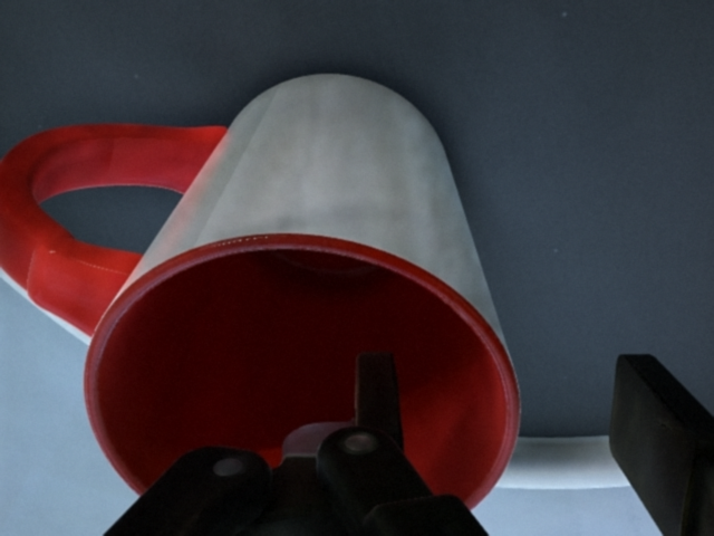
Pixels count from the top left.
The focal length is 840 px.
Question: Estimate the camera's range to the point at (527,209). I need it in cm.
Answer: 26.7 cm

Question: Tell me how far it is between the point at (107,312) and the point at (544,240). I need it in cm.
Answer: 15.7 cm

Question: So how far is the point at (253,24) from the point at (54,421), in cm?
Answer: 20.3 cm

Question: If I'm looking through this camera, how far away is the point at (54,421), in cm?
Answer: 35.6 cm

